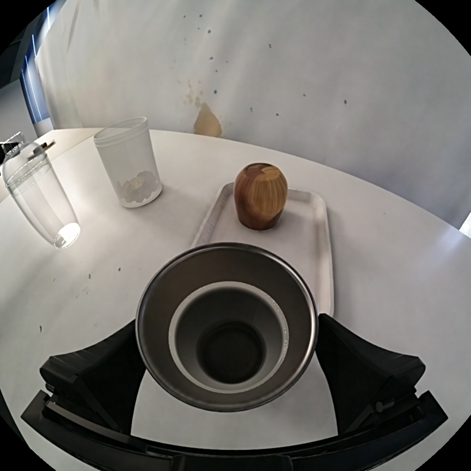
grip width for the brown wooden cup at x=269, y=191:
2.8 inches.
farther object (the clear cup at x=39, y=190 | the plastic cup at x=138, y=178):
The plastic cup.
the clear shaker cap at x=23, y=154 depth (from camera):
5.9 inches.
